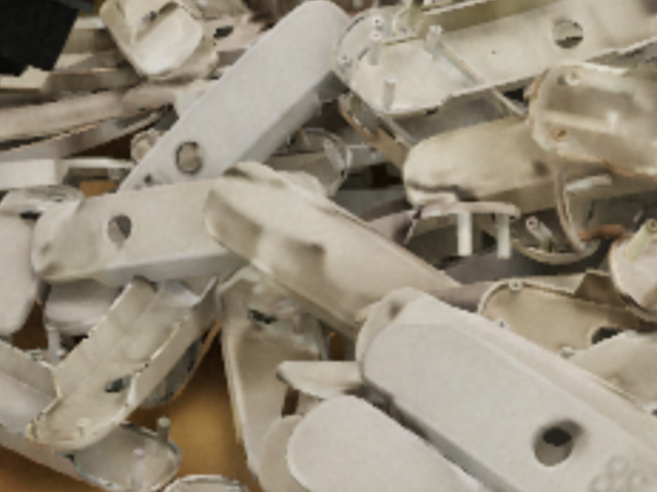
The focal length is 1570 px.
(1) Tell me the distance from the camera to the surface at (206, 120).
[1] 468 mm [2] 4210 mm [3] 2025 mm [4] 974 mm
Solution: [1]
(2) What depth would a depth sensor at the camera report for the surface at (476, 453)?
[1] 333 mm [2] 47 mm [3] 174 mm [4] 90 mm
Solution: [1]
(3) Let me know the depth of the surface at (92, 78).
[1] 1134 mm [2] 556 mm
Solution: [2]
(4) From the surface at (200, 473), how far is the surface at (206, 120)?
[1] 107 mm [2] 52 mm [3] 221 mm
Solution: [1]
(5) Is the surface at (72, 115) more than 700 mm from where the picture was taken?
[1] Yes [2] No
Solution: [2]
